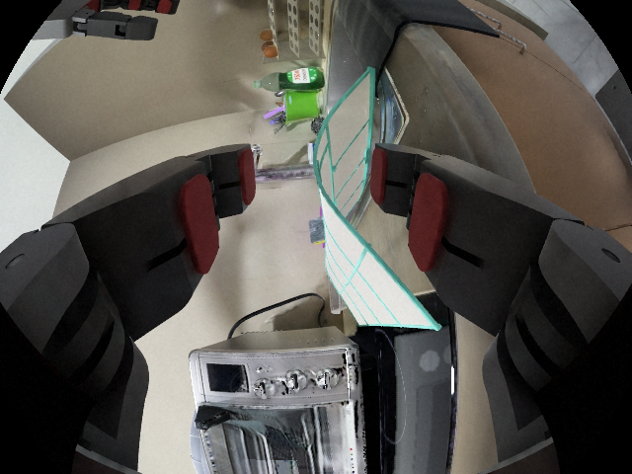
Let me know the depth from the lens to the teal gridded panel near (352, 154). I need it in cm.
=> 30.3 centimeters
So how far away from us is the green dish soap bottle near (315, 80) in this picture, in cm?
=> 68.3 centimeters
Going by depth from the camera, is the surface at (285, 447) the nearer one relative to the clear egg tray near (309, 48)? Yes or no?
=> yes
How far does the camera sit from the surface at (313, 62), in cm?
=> 72.6 centimeters
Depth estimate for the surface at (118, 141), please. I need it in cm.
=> 89.0 centimeters
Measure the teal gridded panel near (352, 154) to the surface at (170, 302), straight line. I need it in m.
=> 0.287 meters
